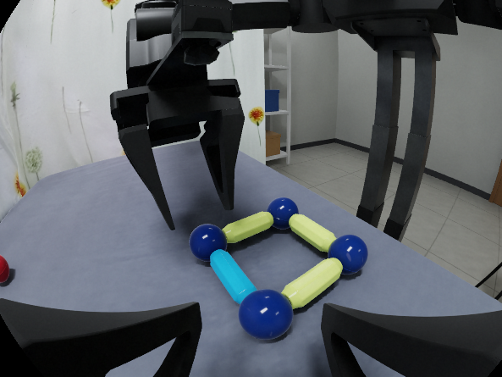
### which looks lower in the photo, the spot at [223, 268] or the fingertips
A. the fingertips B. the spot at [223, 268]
A

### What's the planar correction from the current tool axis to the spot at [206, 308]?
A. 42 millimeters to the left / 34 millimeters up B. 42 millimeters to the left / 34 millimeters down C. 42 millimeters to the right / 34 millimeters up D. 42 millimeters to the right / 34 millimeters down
B

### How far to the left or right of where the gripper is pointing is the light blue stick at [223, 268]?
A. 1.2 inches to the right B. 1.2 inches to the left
B

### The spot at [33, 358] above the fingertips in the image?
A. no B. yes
A

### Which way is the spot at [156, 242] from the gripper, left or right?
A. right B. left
B

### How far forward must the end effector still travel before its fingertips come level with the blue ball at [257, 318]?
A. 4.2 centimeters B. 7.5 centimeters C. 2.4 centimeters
C

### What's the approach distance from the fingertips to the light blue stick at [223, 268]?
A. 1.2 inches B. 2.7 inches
B

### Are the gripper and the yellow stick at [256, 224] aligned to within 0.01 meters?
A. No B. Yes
A

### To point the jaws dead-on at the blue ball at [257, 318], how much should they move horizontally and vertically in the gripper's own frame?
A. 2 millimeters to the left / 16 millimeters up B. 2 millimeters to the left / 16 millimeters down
B

